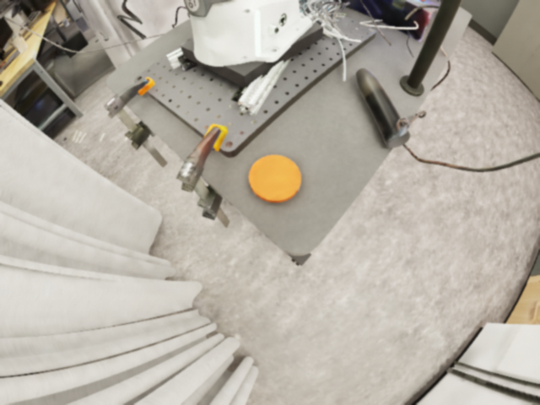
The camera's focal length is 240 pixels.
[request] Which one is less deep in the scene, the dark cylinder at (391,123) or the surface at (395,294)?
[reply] The dark cylinder at (391,123) is closest.
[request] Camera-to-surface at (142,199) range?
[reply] Close to 132.5 cm.
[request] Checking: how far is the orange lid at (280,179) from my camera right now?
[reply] 31.6 cm, roughly.
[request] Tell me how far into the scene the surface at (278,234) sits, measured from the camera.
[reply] Its depth is about 30.0 cm.
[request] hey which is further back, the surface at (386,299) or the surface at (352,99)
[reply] The surface at (386,299), it's more distant.
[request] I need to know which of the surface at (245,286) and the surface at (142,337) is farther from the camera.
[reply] The surface at (245,286).
